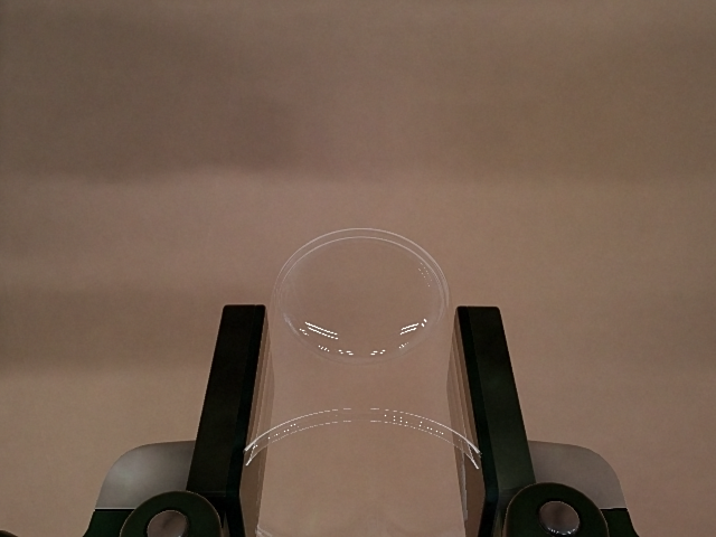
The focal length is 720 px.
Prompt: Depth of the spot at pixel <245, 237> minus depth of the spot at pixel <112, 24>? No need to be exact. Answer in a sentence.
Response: The difference in camera distance, the spot at pixel <245, 237> minus the spot at pixel <112, 24>, is 4 cm.

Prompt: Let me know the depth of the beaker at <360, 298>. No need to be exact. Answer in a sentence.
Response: The z-distance from the camera to the beaker at <360, 298> is 11 cm.

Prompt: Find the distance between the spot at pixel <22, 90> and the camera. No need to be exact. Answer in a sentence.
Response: The picture puts the spot at pixel <22, 90> at a depth of 16 cm.

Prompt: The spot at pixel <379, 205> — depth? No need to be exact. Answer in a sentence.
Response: The spot at pixel <379, 205> is at a depth of 18 cm.

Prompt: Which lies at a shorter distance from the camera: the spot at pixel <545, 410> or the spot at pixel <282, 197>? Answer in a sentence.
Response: Of the two, the spot at pixel <545, 410> and the spot at pixel <282, 197>, the one nearest the camera is the spot at pixel <282, 197>.

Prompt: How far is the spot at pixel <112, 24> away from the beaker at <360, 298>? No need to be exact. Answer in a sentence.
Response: The vector from the spot at pixel <112, 24> to the beaker at <360, 298> has a length of 8 cm.

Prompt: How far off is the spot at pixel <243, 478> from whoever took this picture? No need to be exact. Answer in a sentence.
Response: The depth of the spot at pixel <243, 478> is 10 cm.

